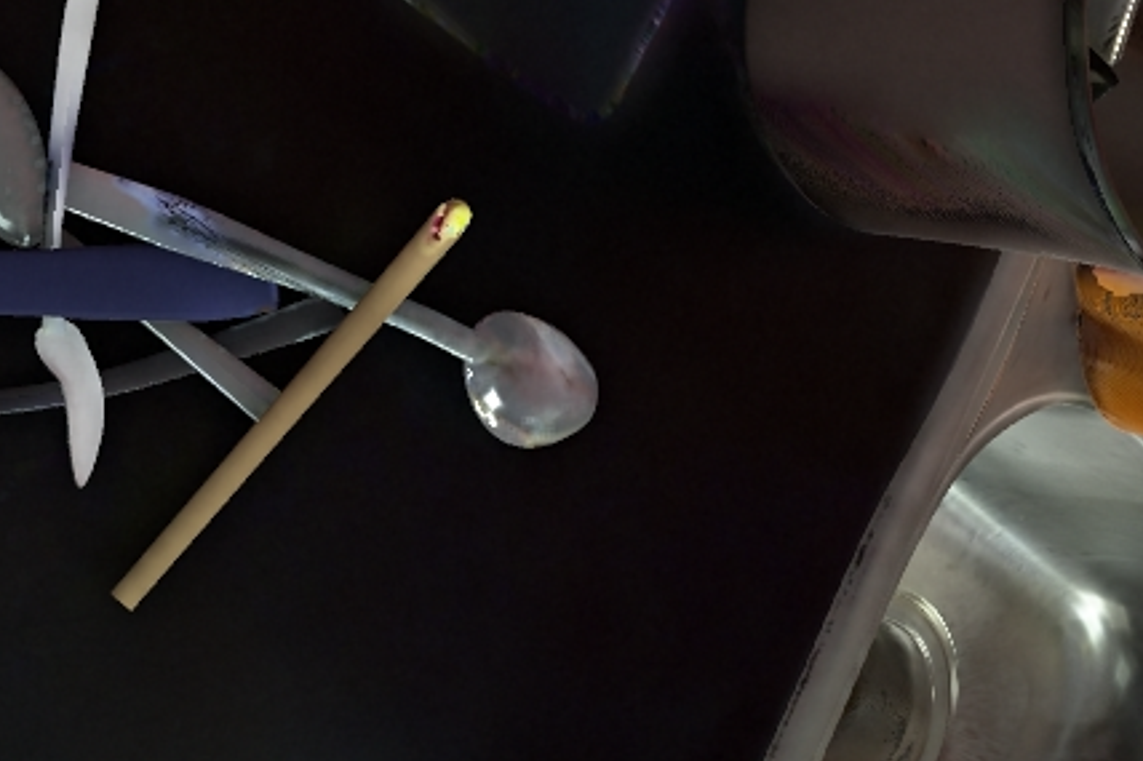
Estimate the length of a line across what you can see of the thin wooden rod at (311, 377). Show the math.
Actual size: about 13.6 cm
Opposite edges: (117, 599), (465, 203)
Size in the image = sqrt((465 - 117)^2 + (599 - 203)^2) = 527 px
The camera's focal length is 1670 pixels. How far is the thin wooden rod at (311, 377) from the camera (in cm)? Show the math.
Depth = focal length * actual size / size in the image = 1670 * 13.6 / 527 = 43.1 cm
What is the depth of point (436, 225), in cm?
44.2
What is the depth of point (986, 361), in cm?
59.8
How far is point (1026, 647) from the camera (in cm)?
82.1
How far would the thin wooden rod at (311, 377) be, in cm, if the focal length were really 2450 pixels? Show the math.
Depth = focal length * actual size / size in the image = 2450 * 13.6 / 527 = 63.2 cm
